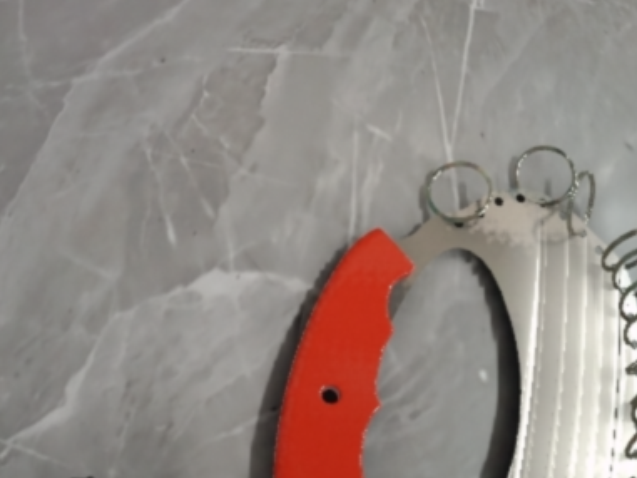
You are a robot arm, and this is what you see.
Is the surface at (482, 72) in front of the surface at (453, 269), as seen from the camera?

no

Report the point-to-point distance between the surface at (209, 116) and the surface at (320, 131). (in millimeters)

about 43mm

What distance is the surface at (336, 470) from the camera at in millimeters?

about 160mm

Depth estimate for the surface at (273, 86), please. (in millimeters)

about 221mm

